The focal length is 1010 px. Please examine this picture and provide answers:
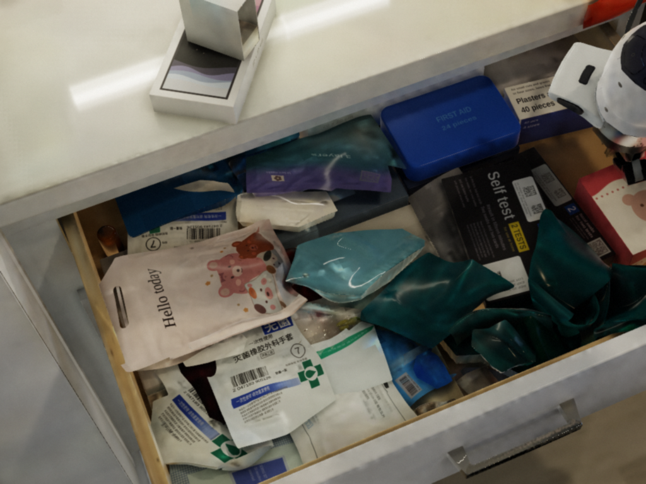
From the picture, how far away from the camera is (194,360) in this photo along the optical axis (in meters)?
1.105

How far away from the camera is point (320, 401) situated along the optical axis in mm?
1089

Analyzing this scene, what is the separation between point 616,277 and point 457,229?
195 millimetres

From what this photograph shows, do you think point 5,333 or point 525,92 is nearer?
point 5,333

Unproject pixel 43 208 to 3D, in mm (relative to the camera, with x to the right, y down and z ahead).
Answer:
(-303, -36, 1091)

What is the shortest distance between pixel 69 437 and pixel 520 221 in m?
0.663

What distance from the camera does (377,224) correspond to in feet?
4.049

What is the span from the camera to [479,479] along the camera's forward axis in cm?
182.4

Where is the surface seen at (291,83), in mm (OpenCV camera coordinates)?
(-35, -178, 1129)

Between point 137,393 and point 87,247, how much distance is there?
0.218 meters

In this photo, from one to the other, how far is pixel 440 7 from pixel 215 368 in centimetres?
49.3

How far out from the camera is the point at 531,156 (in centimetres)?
125.8

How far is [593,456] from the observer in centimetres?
183.7

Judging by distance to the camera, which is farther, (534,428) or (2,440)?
(2,440)

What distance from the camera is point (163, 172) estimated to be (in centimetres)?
117.3

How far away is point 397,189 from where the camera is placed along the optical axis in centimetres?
124.7

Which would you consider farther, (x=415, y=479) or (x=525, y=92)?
(x=525, y=92)
